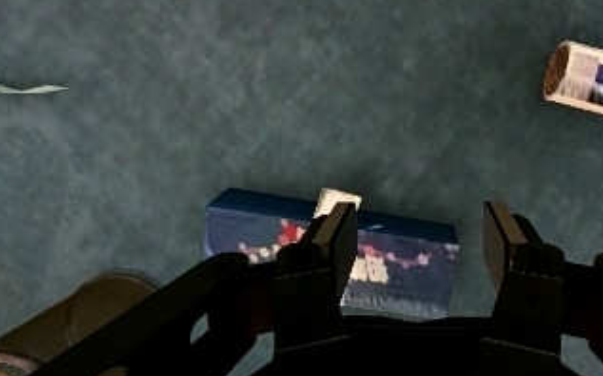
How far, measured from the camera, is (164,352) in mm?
96

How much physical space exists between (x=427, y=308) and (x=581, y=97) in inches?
6.30

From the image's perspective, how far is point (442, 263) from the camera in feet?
0.809

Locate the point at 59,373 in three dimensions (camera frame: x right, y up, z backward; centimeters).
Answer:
(-3.8, -3.1, -8.7)

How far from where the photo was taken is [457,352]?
7.3 cm

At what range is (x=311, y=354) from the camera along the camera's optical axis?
68mm

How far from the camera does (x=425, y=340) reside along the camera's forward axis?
0.078m

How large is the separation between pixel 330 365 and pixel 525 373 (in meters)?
0.028

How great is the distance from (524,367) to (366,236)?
0.653ft

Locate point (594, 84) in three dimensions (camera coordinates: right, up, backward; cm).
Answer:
(16.7, 5.8, -19.6)

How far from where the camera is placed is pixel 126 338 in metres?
0.093

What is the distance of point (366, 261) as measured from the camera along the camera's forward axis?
25.9cm

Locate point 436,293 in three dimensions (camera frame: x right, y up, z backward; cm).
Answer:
(8.8, -6.6, -25.3)

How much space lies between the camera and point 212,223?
0.277 meters

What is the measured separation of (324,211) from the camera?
24.9cm

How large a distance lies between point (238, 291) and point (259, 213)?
6.08 inches
